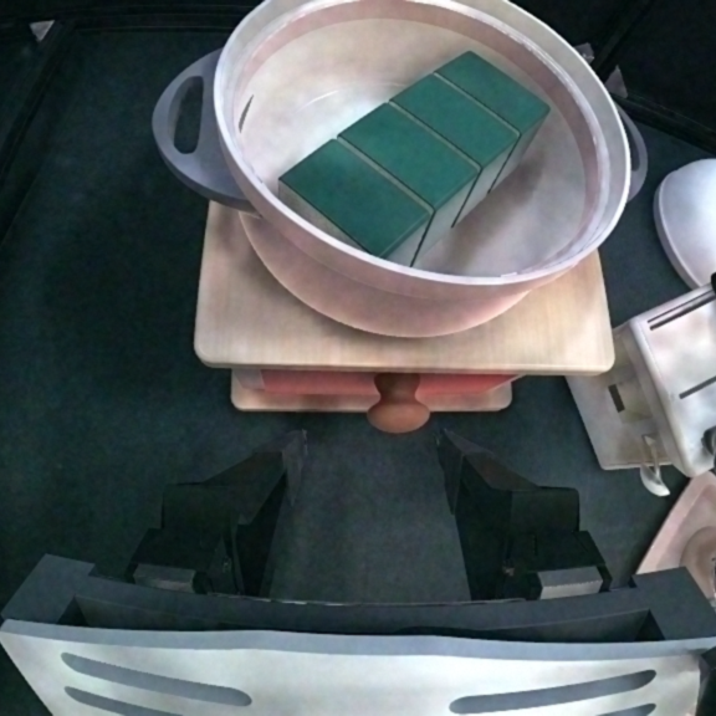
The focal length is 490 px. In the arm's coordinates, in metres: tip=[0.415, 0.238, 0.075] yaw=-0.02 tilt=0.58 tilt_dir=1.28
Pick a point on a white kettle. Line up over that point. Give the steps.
White kettle: pixel (702, 204)
Going straight down, the gripper lands at: (347, 453)
Gap right in the image ≈ 0.245 m
Gap up in the image ≈ 0.163 m
Image right, in the arm's axes = (cos(yaw), sin(yaw)) = (cos(-0.02), sin(-0.02)) = (1.000, -0.020)
Image up, in the arm's axes = (-sin(yaw), cos(yaw)) = (0.020, 1.000)
Move = gap right × image right + gap up × image up = 0.245 × (1.000, -0.020) + 0.163 × (0.020, 1.000) = (0.248, 0.158) m
Goal = tip + move = (0.415, 0.238) + (0.248, 0.158) = (0.663, 0.396) m
Distance to move = √(0.248² + 0.158²) = 0.294 m
Lined up already (within 0.02 m)? 0.294 ≥ 0.02, so no
